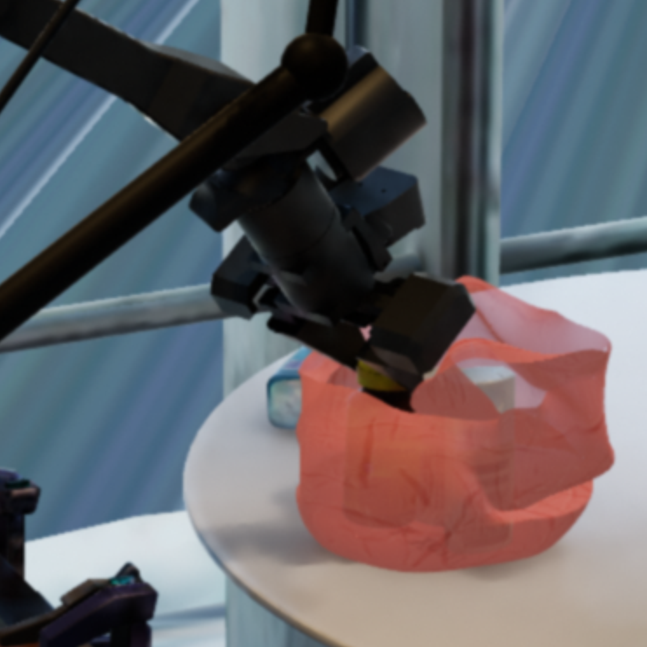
farther item, the point at (107, 300) vs the point at (426, 318) = The point at (107, 300)
point-to-point distance the point at (135, 321)–the red plastic bag at (450, 464) = 0.95 m
the point at (135, 321) depth (from camera) = 3.42 m
the point at (440, 619)–the point at (346, 108) distance = 0.33 m
depth to the red plastic bag at (450, 464) = 2.51 m
the point at (107, 300) distance from the point at (250, 267) = 0.89 m
direct distance the point at (426, 318)–the point at (79, 61) = 0.28 m
